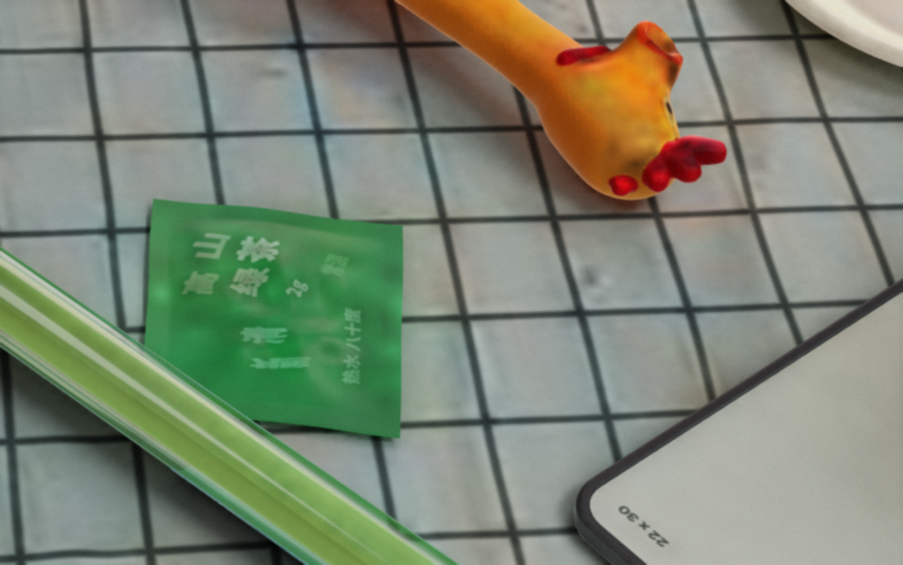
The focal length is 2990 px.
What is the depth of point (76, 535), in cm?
90.4
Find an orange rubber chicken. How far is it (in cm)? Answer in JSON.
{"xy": [622, 100], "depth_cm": 101.8}
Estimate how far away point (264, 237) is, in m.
1.00
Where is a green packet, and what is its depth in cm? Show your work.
Position in the image: (248, 316)
Endpoints: (148, 302), (401, 330)
Size in the image = sqrt((401 - 148)^2 + (330 - 302)^2) = 255 px
Real size: about 8.3 cm
Distance = focal length * real size / size in the image = 2990 * 8.3 / 255 = 97.3 cm
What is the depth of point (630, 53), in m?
1.03
